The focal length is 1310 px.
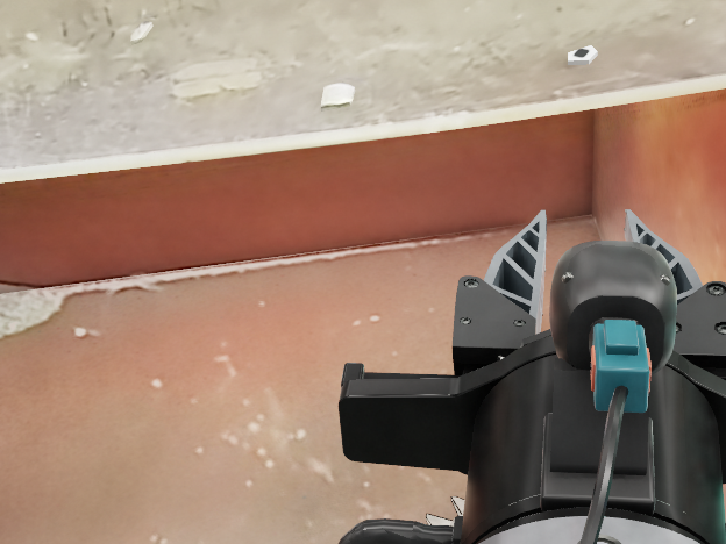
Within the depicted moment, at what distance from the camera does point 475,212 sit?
0.897m

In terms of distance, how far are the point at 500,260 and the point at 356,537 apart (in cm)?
11.0

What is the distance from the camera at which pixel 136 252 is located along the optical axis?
2.924 feet

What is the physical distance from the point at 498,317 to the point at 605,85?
0.508 feet

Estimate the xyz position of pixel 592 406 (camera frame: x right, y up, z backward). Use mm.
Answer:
(53, -31, -306)

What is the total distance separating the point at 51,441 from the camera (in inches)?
31.08

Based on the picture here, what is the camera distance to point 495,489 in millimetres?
323

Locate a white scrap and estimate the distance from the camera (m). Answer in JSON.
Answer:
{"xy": [336, 98], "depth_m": 0.505}

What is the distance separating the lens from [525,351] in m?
0.353

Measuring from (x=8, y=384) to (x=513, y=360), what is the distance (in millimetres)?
550

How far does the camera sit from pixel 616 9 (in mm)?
541

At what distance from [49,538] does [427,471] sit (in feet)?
0.708

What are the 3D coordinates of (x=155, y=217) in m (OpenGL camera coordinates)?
(-0.139, 0.036, -0.874)

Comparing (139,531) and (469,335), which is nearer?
(469,335)

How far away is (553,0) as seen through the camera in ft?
1.810

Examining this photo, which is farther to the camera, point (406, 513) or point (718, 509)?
point (406, 513)

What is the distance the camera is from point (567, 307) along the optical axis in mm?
303

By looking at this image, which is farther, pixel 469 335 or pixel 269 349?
pixel 269 349
